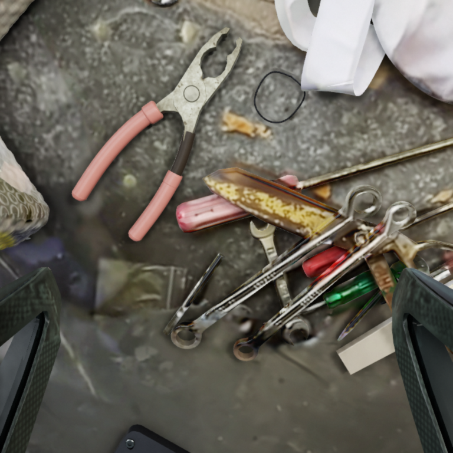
Depth-wise, along the approach, the pink handled pliers located at (193, 89) lies in front of the fingers by 24.9 cm.
Counting only the direction the gripper points, the green screwdriver located at (357, 282) is ahead of the jaw tips by 16.9 cm.
For the fingers to line up with the pink handled pliers located at (193, 89), the hand should shift 2.7 cm left.
